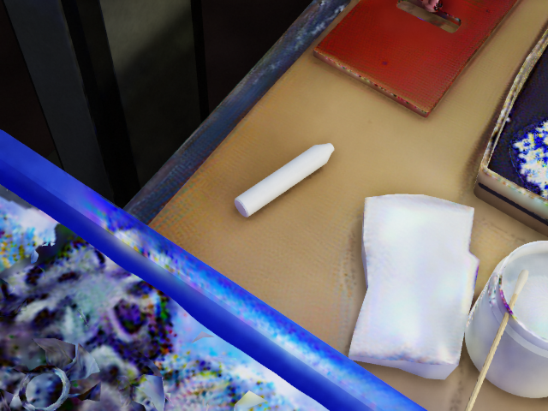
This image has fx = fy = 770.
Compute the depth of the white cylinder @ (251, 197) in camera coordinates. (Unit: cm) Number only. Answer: 50.3
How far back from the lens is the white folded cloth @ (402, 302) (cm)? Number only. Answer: 46.3
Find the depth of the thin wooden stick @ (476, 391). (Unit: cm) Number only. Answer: 36.4
